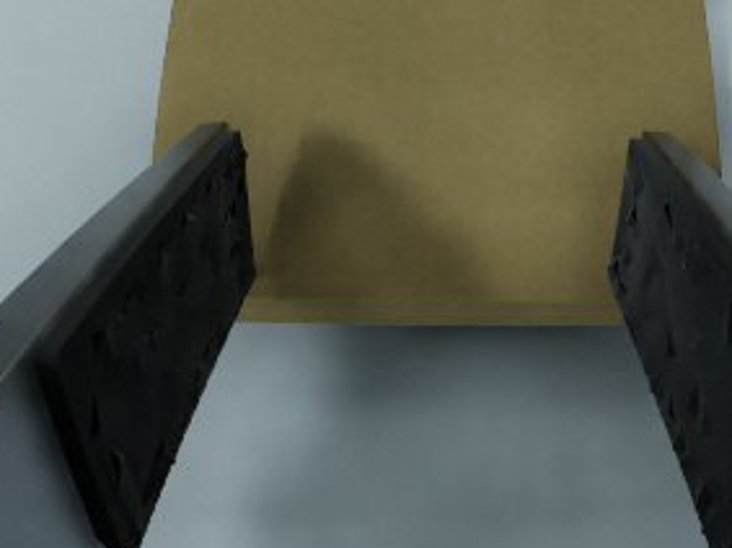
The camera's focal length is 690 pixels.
How far does the spot at pixel <353, 236> lie from the point of view of this shot? Use centimetres. 10.8 centimetres
closer one? the spot at pixel <526, 471> / the spot at pixel <40, 169> the spot at pixel <526, 471>
Guess how far the spot at pixel <332, 474> is from the lens. Use centimetres. 11.7 centimetres
Which has the larger distance to the camera, the spot at pixel <549, 308> or the spot at pixel <658, 303>? the spot at pixel <549, 308>
